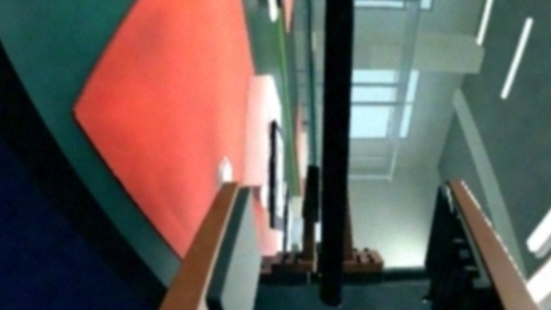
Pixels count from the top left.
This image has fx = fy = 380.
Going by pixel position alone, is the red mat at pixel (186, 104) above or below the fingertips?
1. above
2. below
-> 1
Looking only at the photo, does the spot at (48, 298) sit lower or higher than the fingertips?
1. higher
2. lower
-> 2
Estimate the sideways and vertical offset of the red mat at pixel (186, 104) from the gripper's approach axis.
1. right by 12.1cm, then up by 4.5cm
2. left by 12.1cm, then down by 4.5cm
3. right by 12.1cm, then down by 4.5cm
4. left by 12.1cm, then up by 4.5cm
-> 2
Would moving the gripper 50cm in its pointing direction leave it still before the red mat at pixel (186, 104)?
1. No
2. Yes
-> 1
